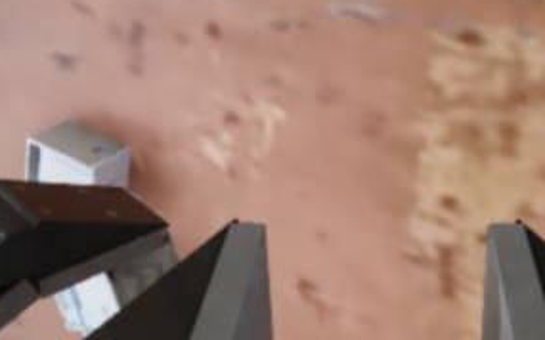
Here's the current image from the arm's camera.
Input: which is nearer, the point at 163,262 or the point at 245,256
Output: point at 245,256
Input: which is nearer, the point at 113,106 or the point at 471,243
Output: point at 471,243
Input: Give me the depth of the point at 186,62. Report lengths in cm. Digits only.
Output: 30.9
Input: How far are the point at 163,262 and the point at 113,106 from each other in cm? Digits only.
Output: 10.4
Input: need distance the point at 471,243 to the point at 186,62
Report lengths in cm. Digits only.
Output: 12.5
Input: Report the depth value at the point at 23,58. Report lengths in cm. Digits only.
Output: 35.0
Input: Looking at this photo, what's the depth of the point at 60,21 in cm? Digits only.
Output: 33.3
